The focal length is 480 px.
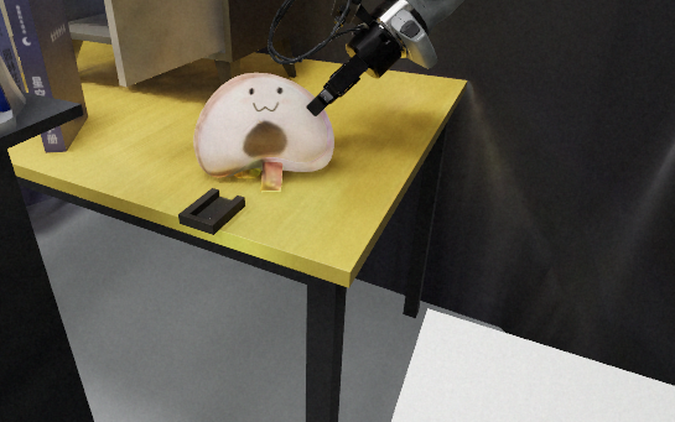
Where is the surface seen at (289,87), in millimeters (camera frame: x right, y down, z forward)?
(-76, -191, 712)

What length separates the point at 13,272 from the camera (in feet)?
1.565

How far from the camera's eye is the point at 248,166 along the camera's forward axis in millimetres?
726

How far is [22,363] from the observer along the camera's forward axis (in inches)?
20.54

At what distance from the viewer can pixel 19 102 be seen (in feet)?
1.409

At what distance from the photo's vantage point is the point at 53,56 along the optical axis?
74.6cm

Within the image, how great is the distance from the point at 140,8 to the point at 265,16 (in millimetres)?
322

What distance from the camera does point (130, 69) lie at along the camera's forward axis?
692 mm

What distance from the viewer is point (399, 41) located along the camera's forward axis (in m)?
0.710

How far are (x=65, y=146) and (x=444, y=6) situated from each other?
2.183 ft

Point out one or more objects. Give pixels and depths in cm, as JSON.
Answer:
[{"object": "plush toy", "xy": [253, 104], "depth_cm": 69.6}]

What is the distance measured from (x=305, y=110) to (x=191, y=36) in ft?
0.876

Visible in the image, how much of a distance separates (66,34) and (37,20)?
13.0 centimetres

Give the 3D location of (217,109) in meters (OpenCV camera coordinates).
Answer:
(-0.184, -0.157, 0.703)

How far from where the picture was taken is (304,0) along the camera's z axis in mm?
1080
